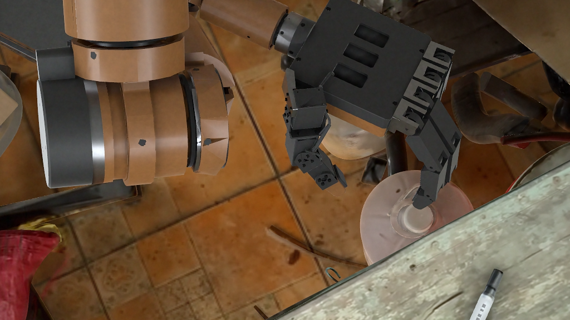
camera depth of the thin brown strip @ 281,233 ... 7.0 ft.
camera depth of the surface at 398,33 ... 4.1 ft.
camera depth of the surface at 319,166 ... 4.1 ft.
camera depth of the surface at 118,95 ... 3.3 ft.
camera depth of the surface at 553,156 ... 5.3 ft.
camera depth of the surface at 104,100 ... 3.3 ft.
